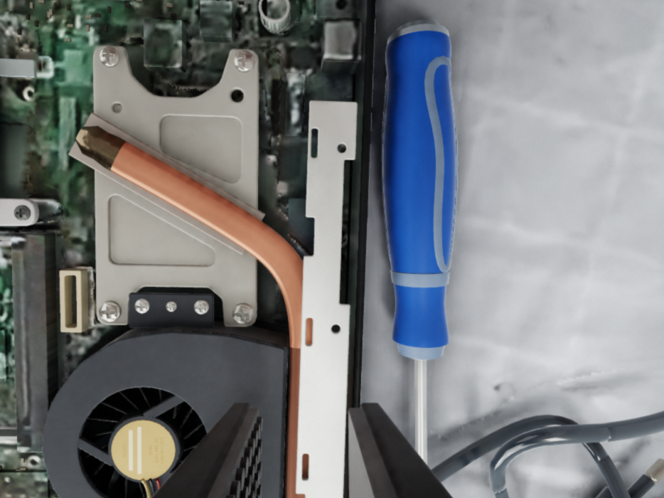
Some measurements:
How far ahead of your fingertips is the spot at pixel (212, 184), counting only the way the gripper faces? approx. 0.5 inches
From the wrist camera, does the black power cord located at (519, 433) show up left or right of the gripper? right
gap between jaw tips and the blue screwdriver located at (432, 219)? approx. 2.6 inches
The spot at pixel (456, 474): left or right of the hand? right
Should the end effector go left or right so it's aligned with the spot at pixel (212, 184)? left
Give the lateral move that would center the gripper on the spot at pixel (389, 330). right 1.1 inches
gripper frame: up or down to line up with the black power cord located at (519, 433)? down
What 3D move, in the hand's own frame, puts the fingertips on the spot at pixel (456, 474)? right 2.1 inches, down 1.1 inches, forward 2.1 inches
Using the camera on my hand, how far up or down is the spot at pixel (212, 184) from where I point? up 2.6 inches
